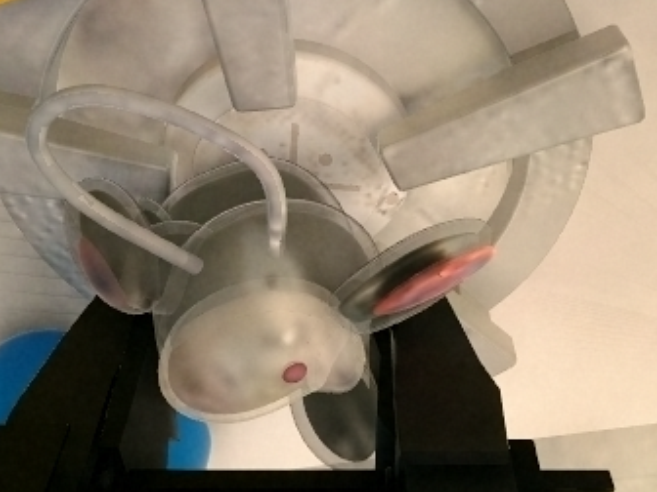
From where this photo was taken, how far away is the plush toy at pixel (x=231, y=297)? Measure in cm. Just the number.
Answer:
10.9
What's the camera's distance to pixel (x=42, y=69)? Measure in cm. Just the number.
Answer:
15.0
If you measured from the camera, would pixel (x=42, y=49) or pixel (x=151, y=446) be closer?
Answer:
pixel (x=151, y=446)
